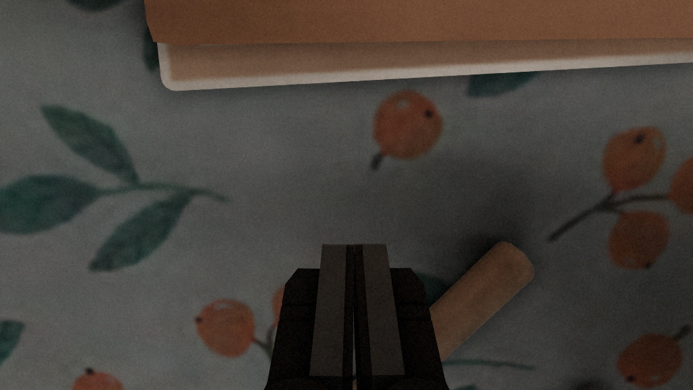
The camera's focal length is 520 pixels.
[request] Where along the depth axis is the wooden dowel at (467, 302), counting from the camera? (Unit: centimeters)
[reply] 17.7cm.
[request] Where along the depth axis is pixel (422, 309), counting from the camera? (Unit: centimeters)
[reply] 9.7cm.
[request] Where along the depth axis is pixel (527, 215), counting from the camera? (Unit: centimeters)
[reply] 18.3cm.
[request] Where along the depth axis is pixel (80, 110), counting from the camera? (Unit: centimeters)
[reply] 16.9cm.
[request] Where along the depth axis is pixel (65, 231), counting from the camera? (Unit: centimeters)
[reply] 18.3cm.
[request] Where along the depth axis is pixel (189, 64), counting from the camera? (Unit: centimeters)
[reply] 15.6cm.
